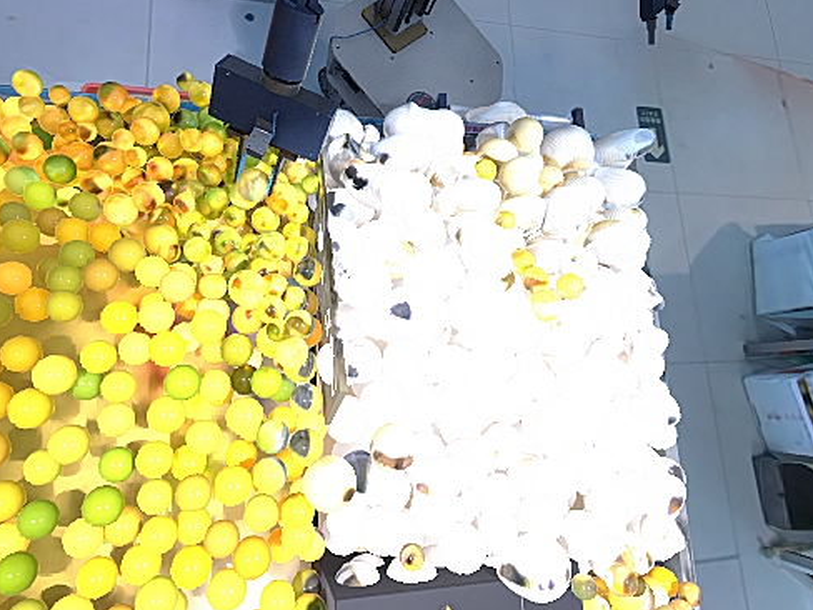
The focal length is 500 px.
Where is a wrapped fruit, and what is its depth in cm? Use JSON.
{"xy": [482, 305], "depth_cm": 82.2}
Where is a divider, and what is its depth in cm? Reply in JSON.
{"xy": [320, 212], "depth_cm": 93.3}
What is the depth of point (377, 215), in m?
1.139
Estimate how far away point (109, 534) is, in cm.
72.2
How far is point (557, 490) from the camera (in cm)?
88.8
